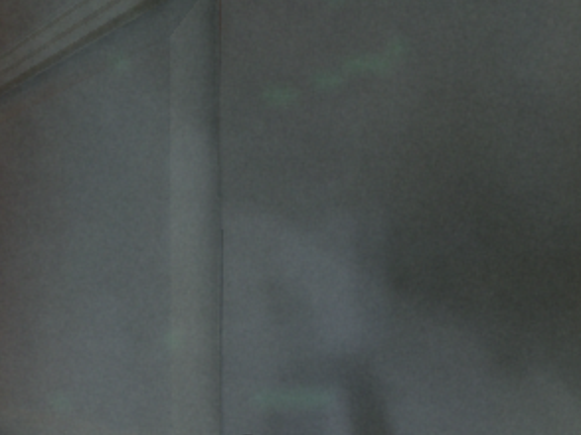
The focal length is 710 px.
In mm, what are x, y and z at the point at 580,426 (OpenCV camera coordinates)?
(66, 47, 155)

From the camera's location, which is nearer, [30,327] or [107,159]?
[107,159]

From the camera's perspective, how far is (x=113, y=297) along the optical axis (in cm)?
32.6

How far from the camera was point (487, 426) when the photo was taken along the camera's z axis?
17.3 centimetres

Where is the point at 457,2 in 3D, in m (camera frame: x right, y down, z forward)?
(0.044, -0.057, 0.191)

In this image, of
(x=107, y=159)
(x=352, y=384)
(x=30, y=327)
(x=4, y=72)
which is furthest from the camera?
(x=4, y=72)

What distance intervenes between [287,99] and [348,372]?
92mm

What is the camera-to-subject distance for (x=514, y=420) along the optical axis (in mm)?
168

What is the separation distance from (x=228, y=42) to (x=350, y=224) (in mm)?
94

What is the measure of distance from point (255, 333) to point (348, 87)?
8.8cm

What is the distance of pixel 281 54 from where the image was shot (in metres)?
0.244

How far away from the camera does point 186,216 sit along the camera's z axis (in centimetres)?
29.3

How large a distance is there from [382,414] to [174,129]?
0.508 feet

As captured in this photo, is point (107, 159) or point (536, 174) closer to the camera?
point (536, 174)

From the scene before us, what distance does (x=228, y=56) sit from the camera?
10.51 inches

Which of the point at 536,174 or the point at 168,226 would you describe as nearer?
the point at 536,174

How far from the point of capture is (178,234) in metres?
0.294

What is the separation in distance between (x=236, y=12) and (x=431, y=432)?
0.163m

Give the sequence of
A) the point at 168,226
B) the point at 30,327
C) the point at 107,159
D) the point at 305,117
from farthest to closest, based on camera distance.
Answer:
the point at 30,327, the point at 107,159, the point at 168,226, the point at 305,117

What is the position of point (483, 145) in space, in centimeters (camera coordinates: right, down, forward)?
(4.9, -1.8, 18.1)

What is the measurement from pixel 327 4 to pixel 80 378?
216mm

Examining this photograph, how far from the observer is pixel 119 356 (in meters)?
0.319

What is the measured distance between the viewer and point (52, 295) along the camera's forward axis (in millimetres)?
374
